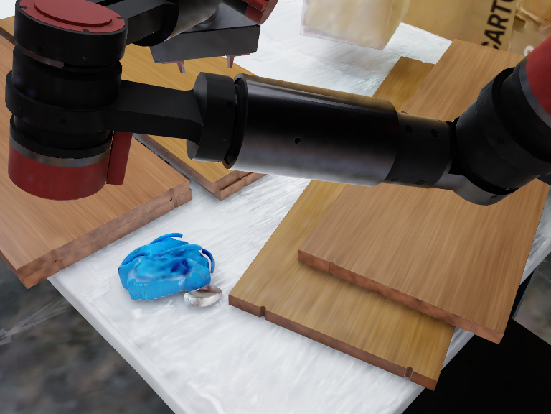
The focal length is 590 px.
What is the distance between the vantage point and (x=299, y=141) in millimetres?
390

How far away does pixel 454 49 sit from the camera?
4.729ft

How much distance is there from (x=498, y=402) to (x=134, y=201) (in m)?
0.863

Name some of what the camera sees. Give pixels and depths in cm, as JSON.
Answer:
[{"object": "large brown wooden panel", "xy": [272, 277], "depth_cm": 90.3}, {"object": "wooden board", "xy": [144, 218], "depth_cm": 100.5}]

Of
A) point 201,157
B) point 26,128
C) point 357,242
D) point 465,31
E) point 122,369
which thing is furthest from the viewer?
point 465,31

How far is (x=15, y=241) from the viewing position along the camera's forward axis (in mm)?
910

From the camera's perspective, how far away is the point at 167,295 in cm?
90.3

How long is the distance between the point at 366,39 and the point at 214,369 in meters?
0.857

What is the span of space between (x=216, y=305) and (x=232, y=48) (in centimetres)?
37.7

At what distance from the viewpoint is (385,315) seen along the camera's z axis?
85.4 cm

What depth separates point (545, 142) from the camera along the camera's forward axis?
1.297 ft

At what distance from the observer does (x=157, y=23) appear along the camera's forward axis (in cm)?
40.7

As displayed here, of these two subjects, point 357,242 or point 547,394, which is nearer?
point 357,242

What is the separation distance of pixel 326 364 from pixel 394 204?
31.6cm

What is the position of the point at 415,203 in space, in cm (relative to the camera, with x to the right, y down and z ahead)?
(24.0, -0.7, 100.6)

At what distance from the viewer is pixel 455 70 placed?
4.478 feet

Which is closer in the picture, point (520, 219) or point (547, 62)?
point (547, 62)

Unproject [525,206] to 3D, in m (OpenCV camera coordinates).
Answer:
(0.428, -0.001, 1.008)
